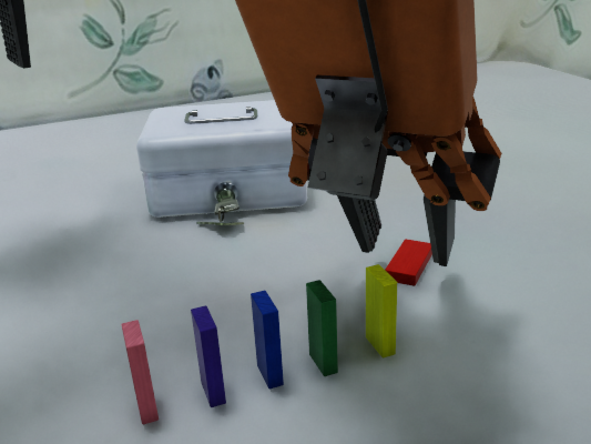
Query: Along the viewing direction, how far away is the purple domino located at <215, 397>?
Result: about 28.6 cm
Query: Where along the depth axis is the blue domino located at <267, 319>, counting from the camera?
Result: about 28.0 cm
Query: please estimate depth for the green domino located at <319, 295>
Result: about 28.9 cm
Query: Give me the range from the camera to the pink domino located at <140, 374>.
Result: about 26.9 cm
